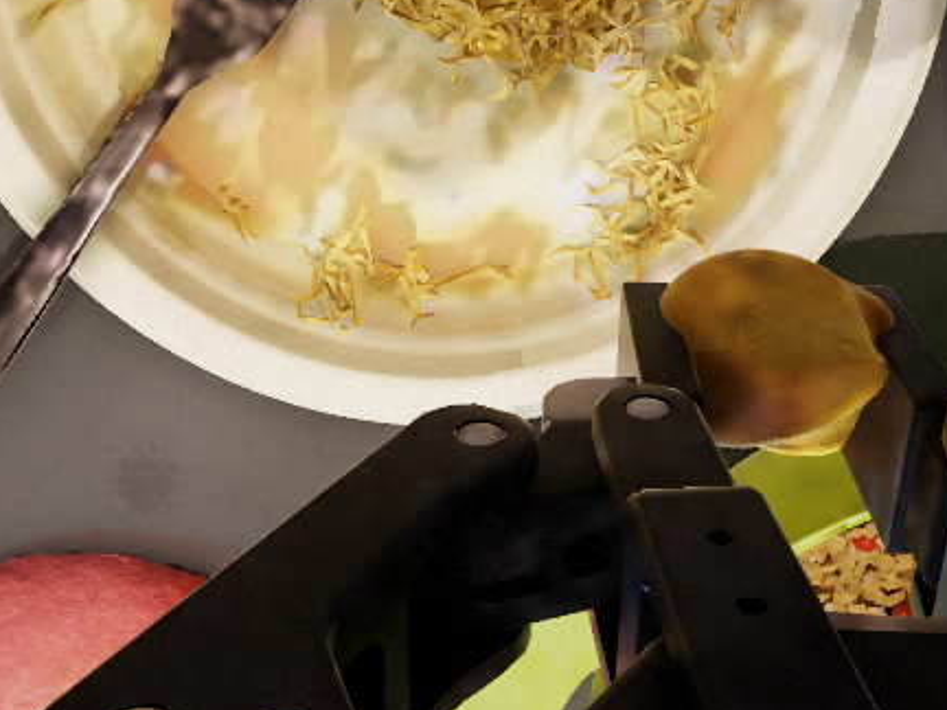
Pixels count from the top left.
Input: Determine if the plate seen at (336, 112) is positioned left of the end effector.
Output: yes
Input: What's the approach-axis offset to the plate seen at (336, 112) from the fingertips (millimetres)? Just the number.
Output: 119
